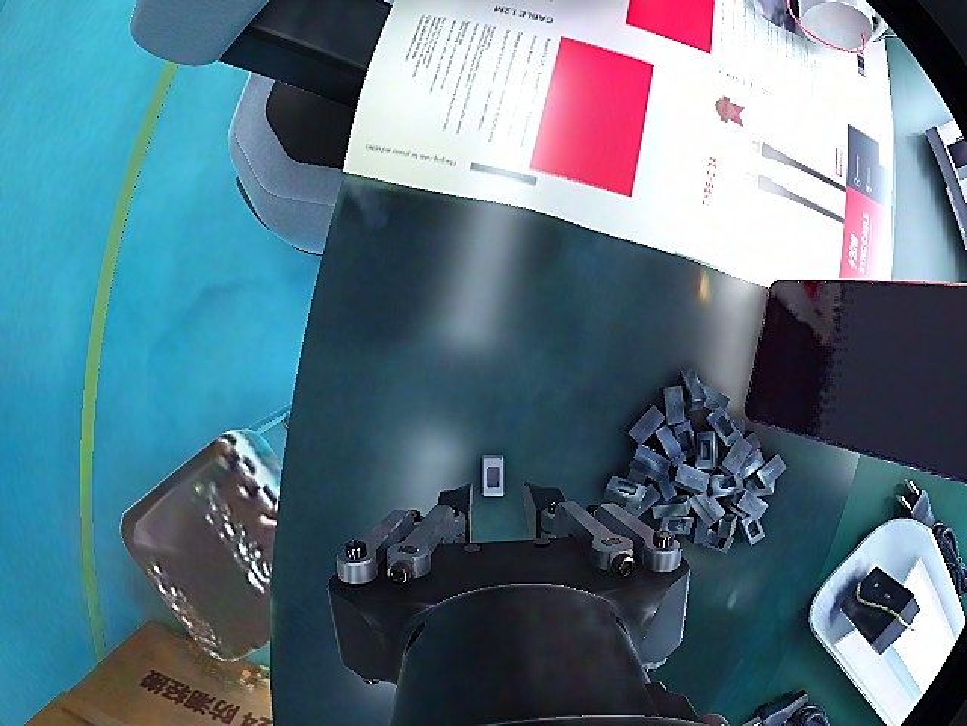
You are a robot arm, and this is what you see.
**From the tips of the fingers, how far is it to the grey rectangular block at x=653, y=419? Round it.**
9 centimetres

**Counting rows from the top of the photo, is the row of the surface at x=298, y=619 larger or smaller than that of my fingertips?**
larger

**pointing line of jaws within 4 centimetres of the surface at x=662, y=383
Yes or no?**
no

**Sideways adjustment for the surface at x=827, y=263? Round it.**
right by 20 centimetres

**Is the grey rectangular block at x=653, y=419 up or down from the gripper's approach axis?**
up

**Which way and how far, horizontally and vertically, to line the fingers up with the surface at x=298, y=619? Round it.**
left by 12 centimetres / down by 10 centimetres

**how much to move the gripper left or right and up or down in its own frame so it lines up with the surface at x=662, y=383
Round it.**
right by 9 centimetres / up by 5 centimetres

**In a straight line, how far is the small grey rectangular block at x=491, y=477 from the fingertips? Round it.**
2 centimetres

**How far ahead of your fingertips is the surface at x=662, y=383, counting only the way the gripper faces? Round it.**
2 centimetres

